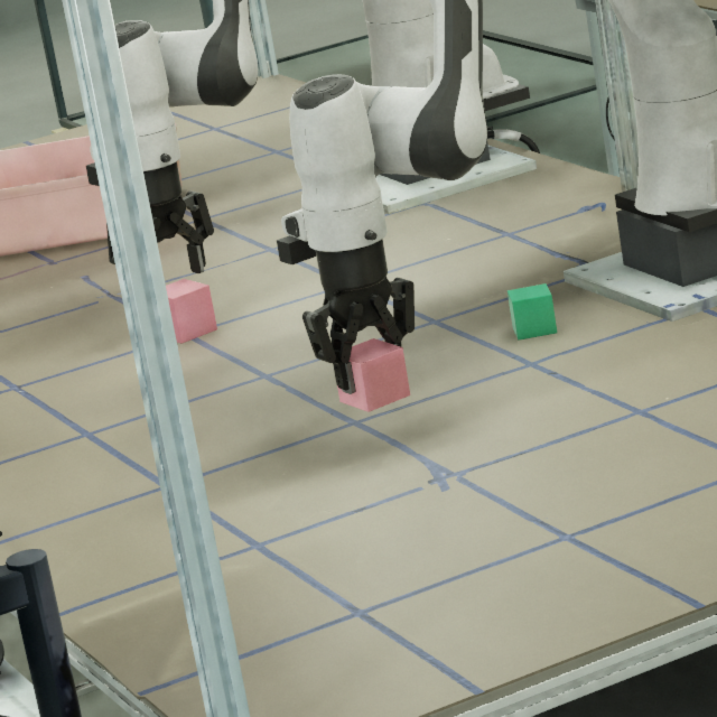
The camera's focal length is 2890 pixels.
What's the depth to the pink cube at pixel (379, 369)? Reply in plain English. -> Estimated at 3.20 meters.
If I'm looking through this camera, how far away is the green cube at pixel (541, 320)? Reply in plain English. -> Around 3.50 meters.
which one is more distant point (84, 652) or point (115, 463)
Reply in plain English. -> The more distant is point (115, 463).
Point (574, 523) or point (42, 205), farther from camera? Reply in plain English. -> I'd go with point (42, 205).
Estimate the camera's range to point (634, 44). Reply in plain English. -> Its depth is about 3.51 meters.
